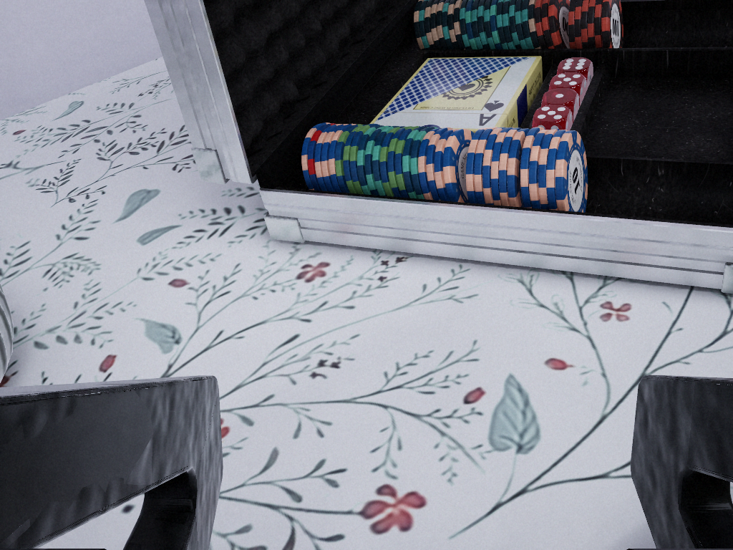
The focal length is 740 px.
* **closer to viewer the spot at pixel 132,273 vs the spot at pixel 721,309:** spot at pixel 721,309
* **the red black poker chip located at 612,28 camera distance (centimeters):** 38.4
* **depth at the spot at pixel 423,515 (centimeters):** 22.0
